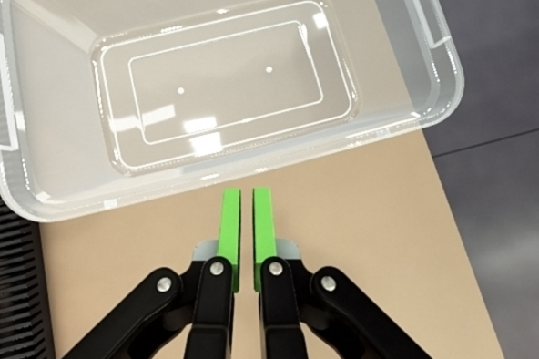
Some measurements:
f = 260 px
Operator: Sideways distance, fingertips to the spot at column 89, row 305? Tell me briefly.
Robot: Close to 15.6 centimeters left.
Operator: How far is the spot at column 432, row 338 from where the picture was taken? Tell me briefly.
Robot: 25.8 centimeters, roughly.
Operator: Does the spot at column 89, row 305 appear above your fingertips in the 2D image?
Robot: No.
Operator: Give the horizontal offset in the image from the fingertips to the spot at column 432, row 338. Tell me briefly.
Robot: 18.4 centimeters right or so.
